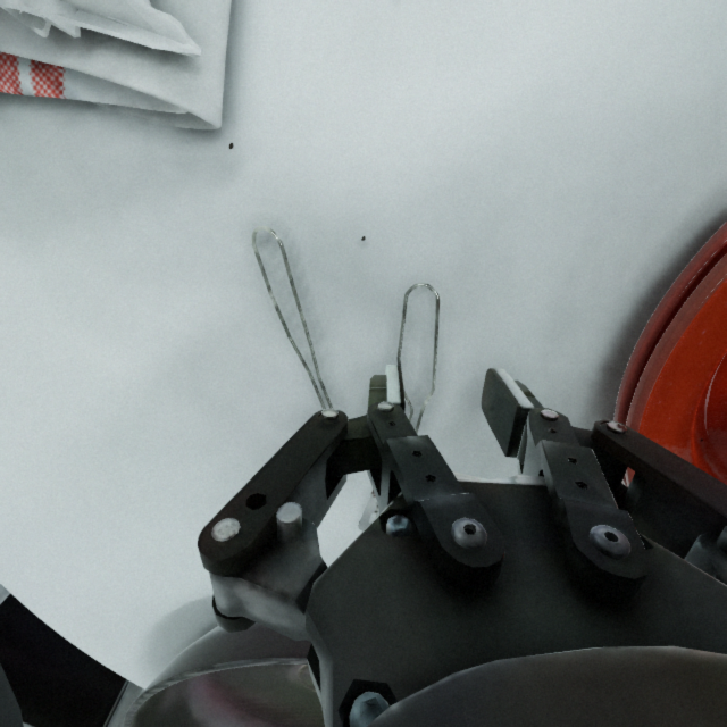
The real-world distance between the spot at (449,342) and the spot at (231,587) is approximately 146 millimetres.
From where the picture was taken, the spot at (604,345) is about 185 millimetres away.
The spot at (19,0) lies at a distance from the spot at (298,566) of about 147 millimetres.
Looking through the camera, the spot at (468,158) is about 149 millimetres away.
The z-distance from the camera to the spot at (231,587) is 74 millimetres.
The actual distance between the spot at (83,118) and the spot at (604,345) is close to 258 millimetres.
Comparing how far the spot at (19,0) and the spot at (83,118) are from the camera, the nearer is the spot at (19,0).
